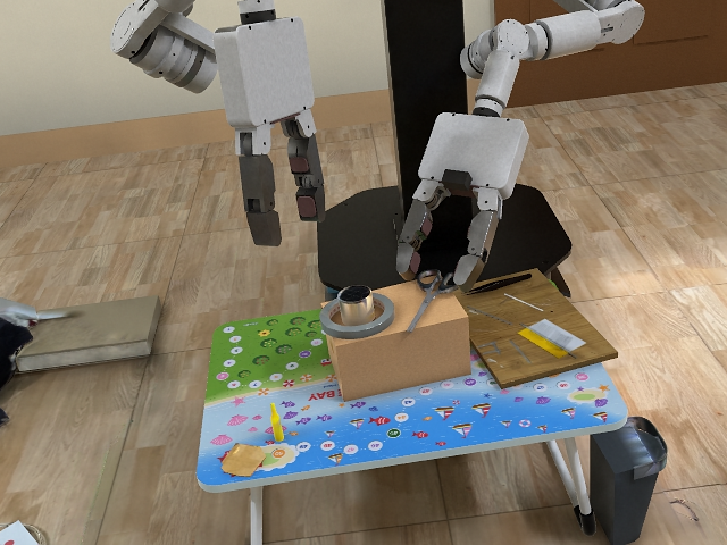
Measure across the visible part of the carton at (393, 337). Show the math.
Actual size ≈ 22.3 cm
Edges: (328, 352), (467, 321)
Size in the image = sqrt((467 - 328)^2 + (352 - 321)^2) = 142 px
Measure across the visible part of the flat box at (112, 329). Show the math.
Actual size ≈ 29.1 cm
Edges: (33, 340), (157, 324)
Size in the image = sqrt((157 - 33)^2 + (340 - 324)^2) = 125 px
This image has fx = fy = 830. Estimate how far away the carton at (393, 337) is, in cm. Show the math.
Distance from the camera = focal length * actual size / size in the image = 830 * 22.3 / 142 = 130.3 cm
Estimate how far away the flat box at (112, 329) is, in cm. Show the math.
Distance from the camera = focal length * actual size / size in the image = 830 * 29.1 / 125 = 193.2 cm
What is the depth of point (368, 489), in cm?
149.7
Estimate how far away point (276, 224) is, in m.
1.130
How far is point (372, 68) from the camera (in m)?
3.047
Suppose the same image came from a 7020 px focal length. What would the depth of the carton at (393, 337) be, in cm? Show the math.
Distance from the camera = focal length * actual size / size in the image = 7020 * 22.3 / 142 = 1102.4 cm
